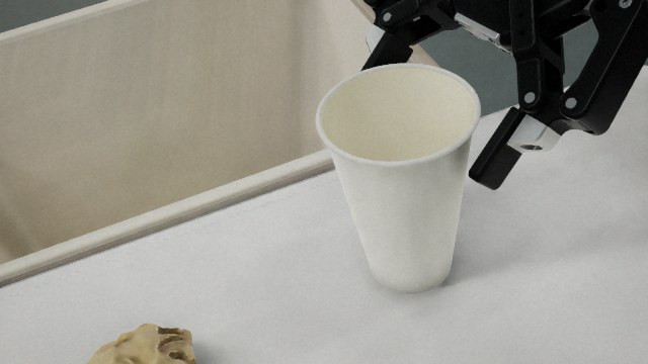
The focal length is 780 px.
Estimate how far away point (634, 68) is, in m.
0.340
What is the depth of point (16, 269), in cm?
49.1
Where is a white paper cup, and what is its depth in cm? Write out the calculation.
Pixel: (394, 141)
Opposite edges: (369, 263), (408, 63)
Apparent size = sqrt((408 - 369)^2 + (263 - 63)^2) = 204 px
True size: about 10.9 cm
Depth = focal length * true size / apparent size = 780 * 10.9 / 204 = 41.7 cm
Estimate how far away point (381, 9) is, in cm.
42.1
